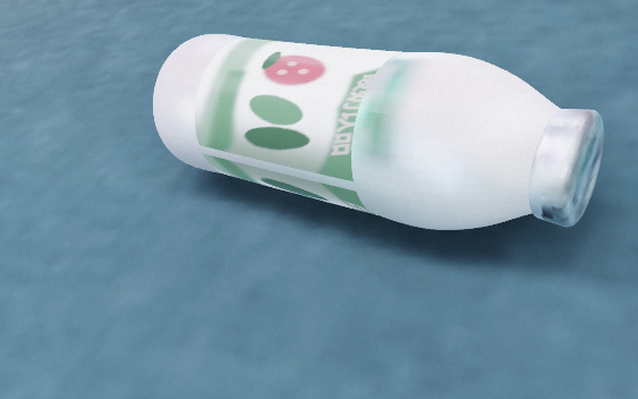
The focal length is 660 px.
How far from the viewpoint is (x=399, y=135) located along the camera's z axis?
138 millimetres

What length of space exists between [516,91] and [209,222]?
0.087m

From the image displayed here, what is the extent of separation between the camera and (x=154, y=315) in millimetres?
162

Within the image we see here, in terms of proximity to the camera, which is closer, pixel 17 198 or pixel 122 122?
pixel 17 198

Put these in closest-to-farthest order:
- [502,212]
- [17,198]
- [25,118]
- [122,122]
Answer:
1. [502,212]
2. [17,198]
3. [122,122]
4. [25,118]

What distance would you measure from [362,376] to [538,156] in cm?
5.5

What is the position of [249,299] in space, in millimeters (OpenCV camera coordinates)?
(-17, 24, 159)

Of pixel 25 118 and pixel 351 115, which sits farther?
pixel 25 118

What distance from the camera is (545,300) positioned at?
14.3cm

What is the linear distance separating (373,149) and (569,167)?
3.6cm

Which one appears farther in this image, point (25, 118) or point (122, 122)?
point (25, 118)

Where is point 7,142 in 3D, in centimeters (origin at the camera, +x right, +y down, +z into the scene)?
(-12.3, -2.2, 24.8)

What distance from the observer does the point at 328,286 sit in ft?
0.517

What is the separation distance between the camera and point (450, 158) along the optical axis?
0.443ft

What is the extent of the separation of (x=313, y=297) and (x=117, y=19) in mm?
218

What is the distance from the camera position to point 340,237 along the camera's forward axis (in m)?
0.168

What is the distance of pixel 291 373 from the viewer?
142 millimetres

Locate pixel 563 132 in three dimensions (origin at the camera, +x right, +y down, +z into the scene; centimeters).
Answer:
(4.5, -1.3, 13.1)

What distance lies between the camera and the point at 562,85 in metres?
0.194

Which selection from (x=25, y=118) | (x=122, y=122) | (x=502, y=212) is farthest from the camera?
(x=25, y=118)

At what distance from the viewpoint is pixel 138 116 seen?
0.238 metres

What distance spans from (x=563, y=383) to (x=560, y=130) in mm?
46
